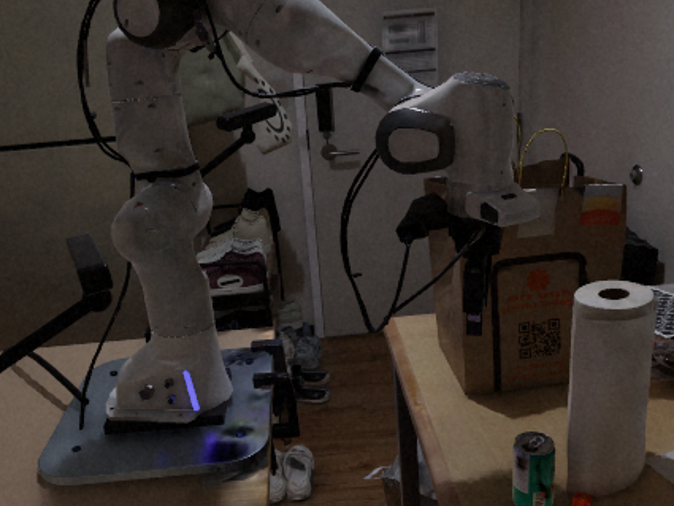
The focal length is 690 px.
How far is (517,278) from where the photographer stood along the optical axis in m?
1.236

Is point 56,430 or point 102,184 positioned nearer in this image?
point 56,430

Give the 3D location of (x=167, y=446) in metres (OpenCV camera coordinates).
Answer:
(-0.277, 0.316, 1.119)

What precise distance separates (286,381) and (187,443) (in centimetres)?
22.9

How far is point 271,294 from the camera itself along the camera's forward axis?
2.795 m

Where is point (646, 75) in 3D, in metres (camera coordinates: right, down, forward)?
(0.954, -0.547, 2.179)

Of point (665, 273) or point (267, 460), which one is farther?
point (665, 273)

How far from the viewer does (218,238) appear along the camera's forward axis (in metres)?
2.803

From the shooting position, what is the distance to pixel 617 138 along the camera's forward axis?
7.889 feet

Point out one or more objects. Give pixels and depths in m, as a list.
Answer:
- beverage can [528,451]: 0.976 m
- paper towel roll [624,357]: 0.941 m

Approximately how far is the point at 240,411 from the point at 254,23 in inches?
25.71

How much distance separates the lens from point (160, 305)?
1.129m

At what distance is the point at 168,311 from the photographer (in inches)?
44.55

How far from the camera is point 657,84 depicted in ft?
6.949

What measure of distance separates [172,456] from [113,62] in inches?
24.10

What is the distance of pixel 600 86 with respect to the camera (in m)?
2.506

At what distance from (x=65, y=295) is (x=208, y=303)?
1368mm

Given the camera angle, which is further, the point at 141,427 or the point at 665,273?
the point at 665,273
